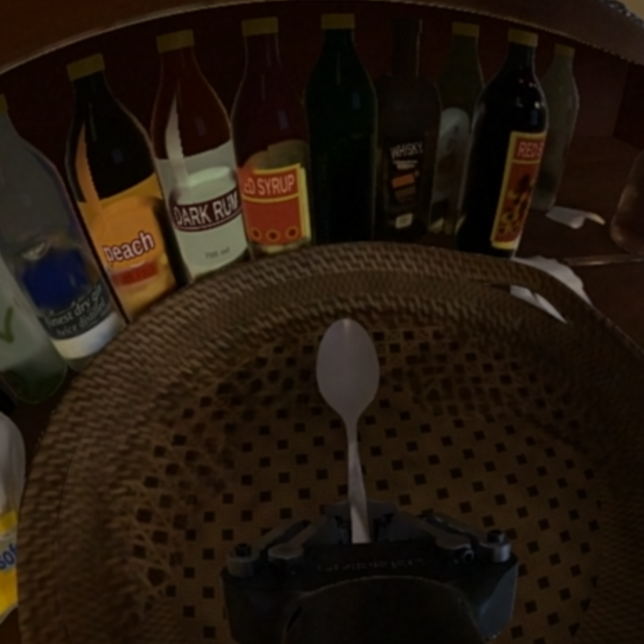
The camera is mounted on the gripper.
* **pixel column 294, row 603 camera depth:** 7.8cm
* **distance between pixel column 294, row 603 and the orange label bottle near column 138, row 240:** 29.9cm
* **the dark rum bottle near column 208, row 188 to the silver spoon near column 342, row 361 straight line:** 18.0cm
